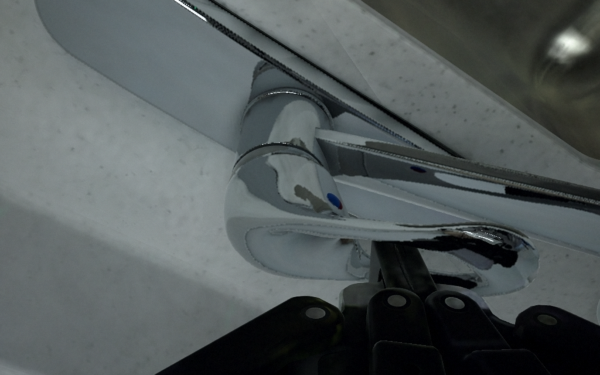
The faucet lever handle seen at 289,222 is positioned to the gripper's left.
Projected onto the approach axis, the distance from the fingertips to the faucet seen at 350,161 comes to 0.073 meters.
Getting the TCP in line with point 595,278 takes 0.161 meters to the right and 0.098 meters down.
